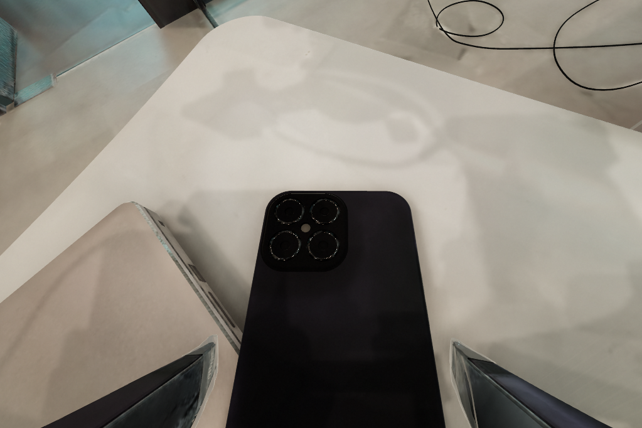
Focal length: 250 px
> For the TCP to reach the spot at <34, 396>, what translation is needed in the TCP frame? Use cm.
Looks like 13.9 cm left, 3.3 cm down and 1.8 cm forward.
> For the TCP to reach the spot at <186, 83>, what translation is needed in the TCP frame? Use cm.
Looks like 13.4 cm left, 15.7 cm up and 13.9 cm forward.
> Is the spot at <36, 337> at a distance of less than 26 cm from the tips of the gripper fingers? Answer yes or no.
Yes
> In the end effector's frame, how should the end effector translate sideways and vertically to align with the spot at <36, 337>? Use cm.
The in-plane displacement from the gripper axis to the spot at <36, 337> amounts to 15.1 cm left and 1.2 cm down.
